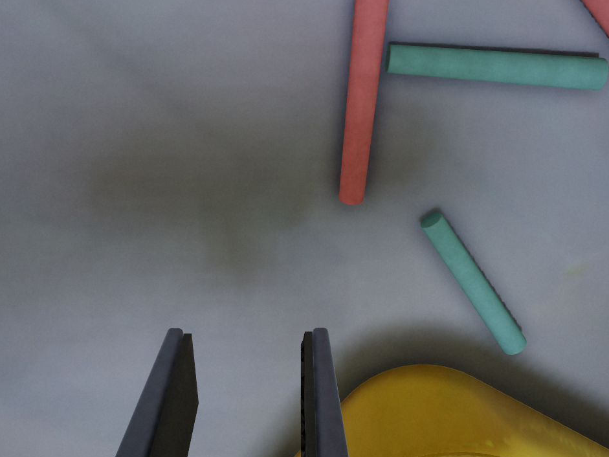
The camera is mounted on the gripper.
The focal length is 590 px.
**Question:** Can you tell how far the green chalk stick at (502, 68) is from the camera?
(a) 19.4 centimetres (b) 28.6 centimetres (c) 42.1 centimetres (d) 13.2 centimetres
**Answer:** (a) 19.4 centimetres

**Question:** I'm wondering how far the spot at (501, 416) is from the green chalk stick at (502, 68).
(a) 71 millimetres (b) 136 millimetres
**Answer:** (b) 136 millimetres

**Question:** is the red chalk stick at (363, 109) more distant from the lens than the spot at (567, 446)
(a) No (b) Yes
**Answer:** (a) No

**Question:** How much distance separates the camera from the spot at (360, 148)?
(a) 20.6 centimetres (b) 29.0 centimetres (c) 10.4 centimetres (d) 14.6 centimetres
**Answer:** (a) 20.6 centimetres

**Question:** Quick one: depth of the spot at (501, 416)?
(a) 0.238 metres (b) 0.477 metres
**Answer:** (a) 0.238 metres

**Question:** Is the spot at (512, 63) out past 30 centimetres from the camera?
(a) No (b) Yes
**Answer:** (a) No

